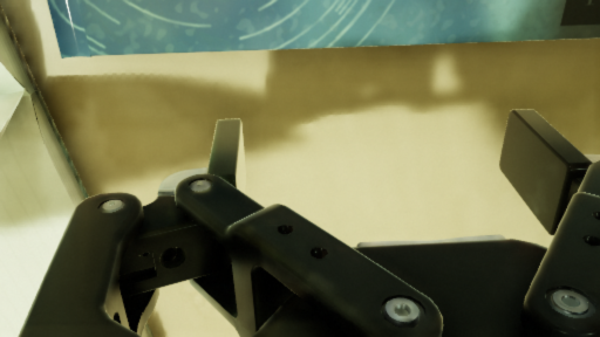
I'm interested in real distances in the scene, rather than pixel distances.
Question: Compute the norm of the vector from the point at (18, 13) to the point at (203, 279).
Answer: ~10.6 cm.

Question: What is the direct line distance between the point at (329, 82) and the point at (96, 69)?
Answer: ~7.8 cm.

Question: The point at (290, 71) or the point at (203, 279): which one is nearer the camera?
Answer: The point at (203, 279).

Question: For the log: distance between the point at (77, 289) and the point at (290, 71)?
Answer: ~10.9 cm.

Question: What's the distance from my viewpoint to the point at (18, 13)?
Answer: ~16.2 cm.

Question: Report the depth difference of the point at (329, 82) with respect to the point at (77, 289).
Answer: ~9.2 cm.

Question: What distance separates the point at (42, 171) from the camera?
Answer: ~17.6 cm.

